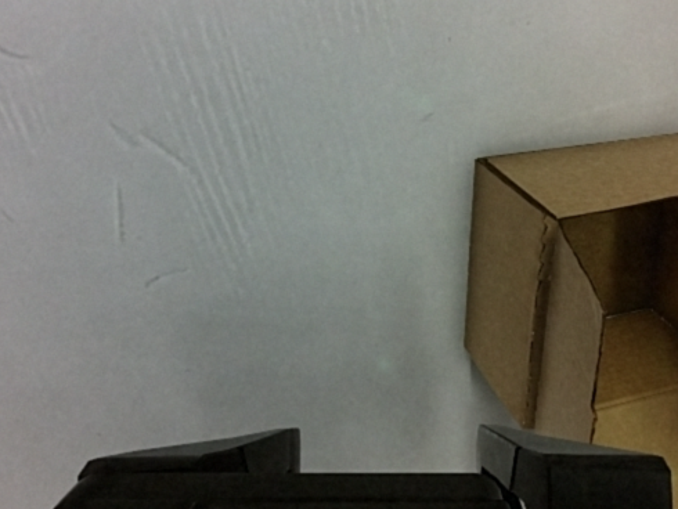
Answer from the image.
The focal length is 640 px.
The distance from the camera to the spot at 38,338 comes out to 26.5 centimetres.
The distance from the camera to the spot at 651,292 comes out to 33.5 centimetres.
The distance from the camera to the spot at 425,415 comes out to 33.6 centimetres.
